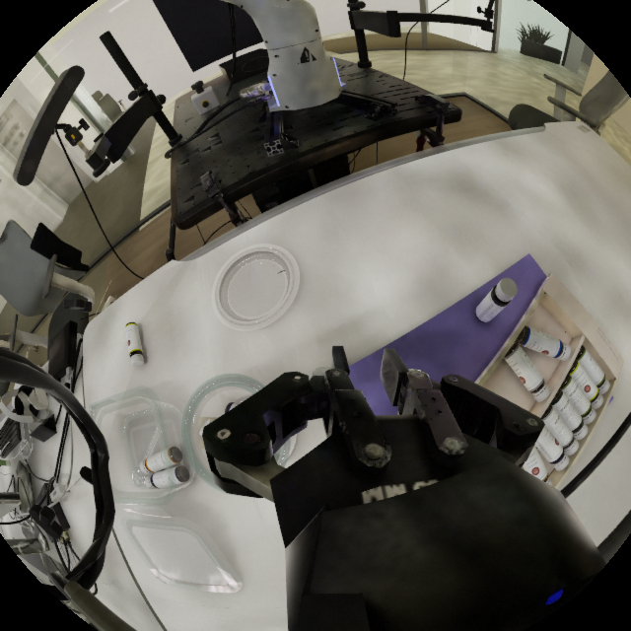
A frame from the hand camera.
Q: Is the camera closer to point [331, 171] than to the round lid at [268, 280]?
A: No.
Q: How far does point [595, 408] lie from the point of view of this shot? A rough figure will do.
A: Point [595, 408] sits about 7 inches away.
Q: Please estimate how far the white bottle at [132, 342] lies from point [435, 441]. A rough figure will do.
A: My estimate is 18 inches.
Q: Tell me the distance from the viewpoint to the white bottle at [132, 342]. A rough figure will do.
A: Estimated at 14 inches.
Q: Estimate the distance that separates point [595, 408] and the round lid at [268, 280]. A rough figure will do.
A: That's roughly 19 inches.
